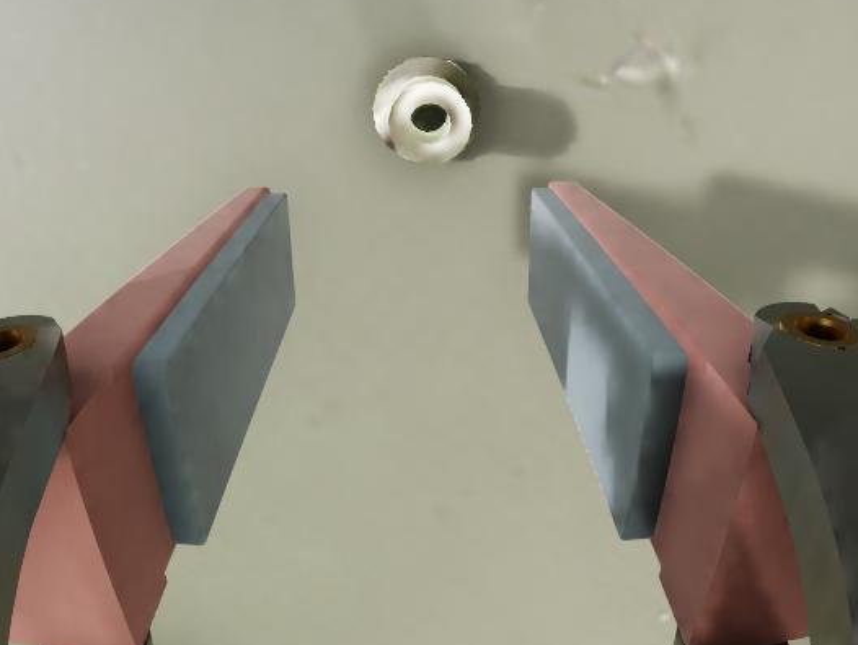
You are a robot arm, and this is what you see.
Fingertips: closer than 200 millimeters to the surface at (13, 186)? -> Yep.
